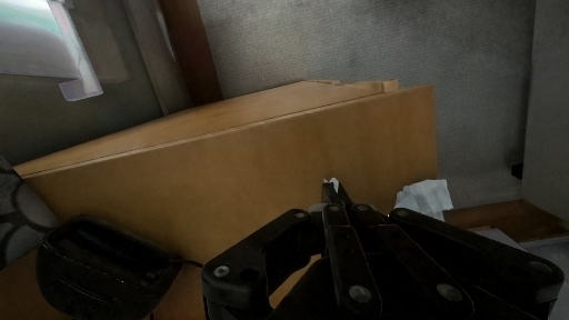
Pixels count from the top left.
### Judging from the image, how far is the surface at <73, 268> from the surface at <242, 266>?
approx. 16 cm

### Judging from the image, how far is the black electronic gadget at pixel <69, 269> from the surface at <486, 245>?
approx. 25 cm

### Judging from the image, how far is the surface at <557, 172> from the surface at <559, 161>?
approx. 4 cm

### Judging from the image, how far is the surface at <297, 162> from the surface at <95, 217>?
approx. 18 cm

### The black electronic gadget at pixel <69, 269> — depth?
approx. 17 cm

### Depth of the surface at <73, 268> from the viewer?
approx. 17 cm

